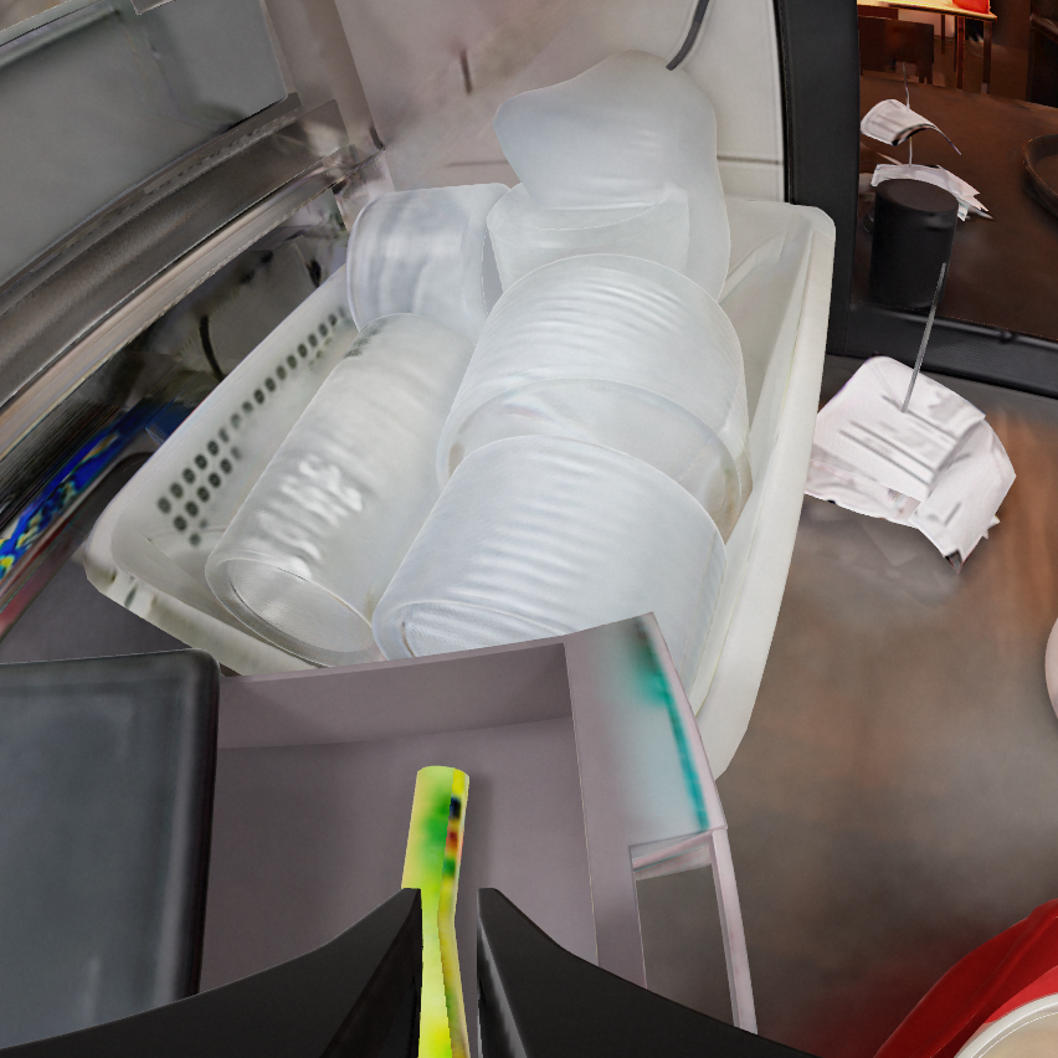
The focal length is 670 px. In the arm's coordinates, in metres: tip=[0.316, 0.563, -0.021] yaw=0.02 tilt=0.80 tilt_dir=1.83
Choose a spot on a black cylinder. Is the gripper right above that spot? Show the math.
Black cylinder: pixel (912, 230)
Where the gripper would land: (526, 956)
Error right in the picture: about 0.268 m
Error up in the picture: about 0.337 m
Picture right, in the arm's axes = (cos(yaw), sin(yaw)) = (cos(0.02), sin(0.02)) = (1.000, 0.020)
Picture up, in the arm's axes = (-sin(yaw), cos(yaw)) = (-0.020, 1.000)
Move = error right * picture right + error up * picture up = 0.268 * (1.000, 0.020) + 0.337 * (-0.020, 1.000) = (0.261, 0.342) m
Target = tip + move = (0.316, 0.563) + (0.261, 0.342) = (0.577, 0.905) m
Length of the move = sqrt(0.261^2 + 0.342^2) = 0.430 m
Lined up (within 0.02 m)? 0.430 >= 0.02, so no
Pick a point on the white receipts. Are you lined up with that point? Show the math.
White receipts: pixel (868, 431)
Where the gripper would land: (526, 956)
Error right in the picture: about 0.189 m
Error up in the picture: about 0.229 m
Picture right, in the arm's axes = (cos(yaw), sin(yaw)) = (cos(0.02), sin(0.02)) = (1.000, 0.020)
Picture up, in the arm's axes = (-sin(yaw), cos(yaw)) = (-0.020, 1.000)
Move = error right * picture right + error up * picture up = 0.189 * (1.000, 0.020) + 0.229 * (-0.020, 1.000) = (0.184, 0.233) m
Target = tip + move = (0.316, 0.563) + (0.184, 0.233) = (0.500, 0.796) m
Length of the move = sqrt(0.184^2 + 0.233^2) = 0.297 m
Lined up (within 0.02 m)? 0.297 >= 0.02, so no
